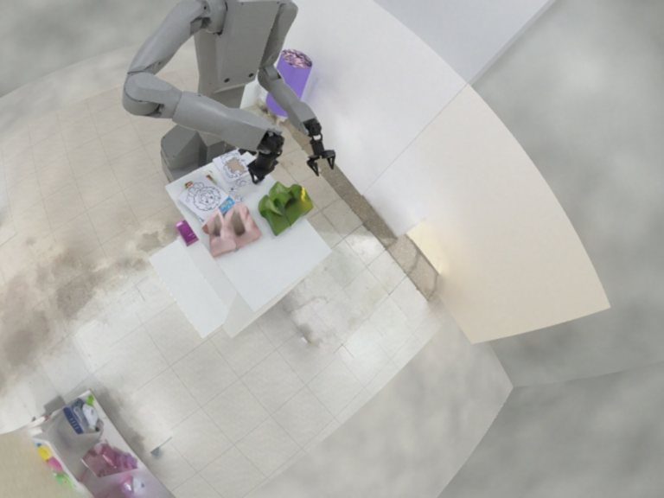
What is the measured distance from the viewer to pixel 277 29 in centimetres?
106.6

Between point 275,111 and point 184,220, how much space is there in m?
1.245

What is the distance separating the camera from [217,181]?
1054 mm

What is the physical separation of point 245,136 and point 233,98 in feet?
2.139

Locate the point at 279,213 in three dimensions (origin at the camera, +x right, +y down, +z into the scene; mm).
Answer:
(-190, -130, 1079)

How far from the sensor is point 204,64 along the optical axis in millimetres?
1084

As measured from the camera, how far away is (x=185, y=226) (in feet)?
4.458

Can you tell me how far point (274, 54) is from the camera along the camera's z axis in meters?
1.240

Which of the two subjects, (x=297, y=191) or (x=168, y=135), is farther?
(x=168, y=135)

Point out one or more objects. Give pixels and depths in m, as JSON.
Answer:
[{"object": "puzzle", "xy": [201, 200], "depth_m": 0.982}]

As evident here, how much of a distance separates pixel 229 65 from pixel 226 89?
0.660 ft

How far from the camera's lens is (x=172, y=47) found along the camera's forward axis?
2.285 ft

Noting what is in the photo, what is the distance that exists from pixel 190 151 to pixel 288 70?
3.234ft

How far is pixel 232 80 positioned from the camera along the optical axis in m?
1.094

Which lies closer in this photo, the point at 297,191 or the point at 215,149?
the point at 297,191

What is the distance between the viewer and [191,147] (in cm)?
166.7

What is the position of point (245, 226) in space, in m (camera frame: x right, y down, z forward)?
(-0.293, -0.075, 1.001)

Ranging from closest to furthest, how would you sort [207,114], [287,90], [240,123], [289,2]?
[207,114] → [240,123] → [289,2] → [287,90]
